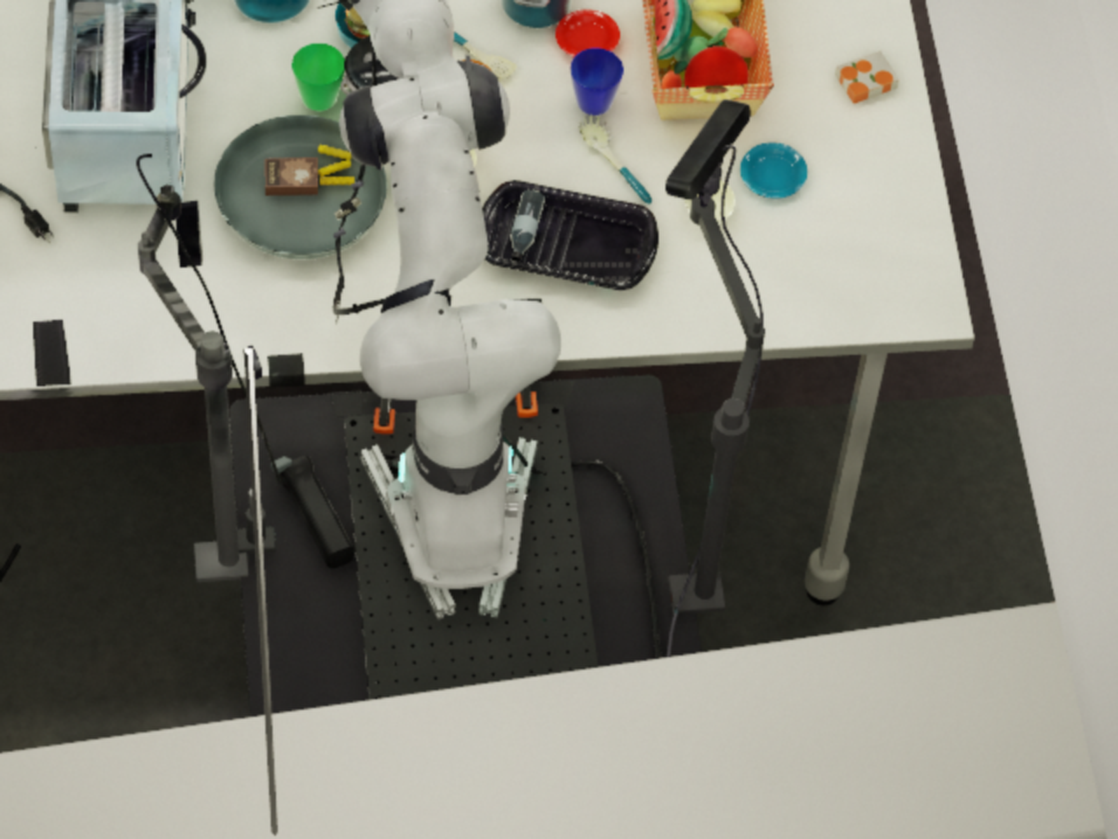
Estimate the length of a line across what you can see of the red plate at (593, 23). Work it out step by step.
Physical span ≈ 9.6 cm
Opposite edges: (555, 37), (618, 26)
Span in pixels = √((618 - 555)² + (37 - 26)²) = 64 px
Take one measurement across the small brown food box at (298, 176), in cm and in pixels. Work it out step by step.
Physical span ≈ 7.4 cm
Opposite edges: (265, 176), (317, 176)
Span in pixels = 317 - 265 = 52 px
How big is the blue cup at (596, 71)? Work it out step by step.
Physical span ≈ 9.5 cm
Opposite edges: (583, 111), (604, 49)
Span in pixels = √((604 - 583)² + (111 - 49)²) = 65 px
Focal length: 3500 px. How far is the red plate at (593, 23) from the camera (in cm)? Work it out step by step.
Depth = focal length × physical span / span in pixels = 3500 × 9.6 / 64 = 525.0 cm
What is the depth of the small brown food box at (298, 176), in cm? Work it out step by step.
Depth = focal length × physical span / span in pixels = 3500 × 7.4 / 52 = 498.1 cm
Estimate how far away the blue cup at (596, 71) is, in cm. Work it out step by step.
Depth = focal length × physical span / span in pixels = 3500 × 9.5 / 65 = 511.5 cm
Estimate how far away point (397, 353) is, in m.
4.367
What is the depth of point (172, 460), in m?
5.704
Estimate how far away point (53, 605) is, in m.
5.549
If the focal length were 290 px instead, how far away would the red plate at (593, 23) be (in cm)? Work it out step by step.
Depth = focal length × physical span / span in pixels = 290 × 9.6 / 64 = 43.5 cm
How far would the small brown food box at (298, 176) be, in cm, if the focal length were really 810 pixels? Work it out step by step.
Depth = focal length × physical span / span in pixels = 810 × 7.4 / 52 = 115.3 cm
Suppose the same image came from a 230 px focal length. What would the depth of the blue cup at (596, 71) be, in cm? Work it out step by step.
Depth = focal length × physical span / span in pixels = 230 × 9.5 / 65 = 33.6 cm
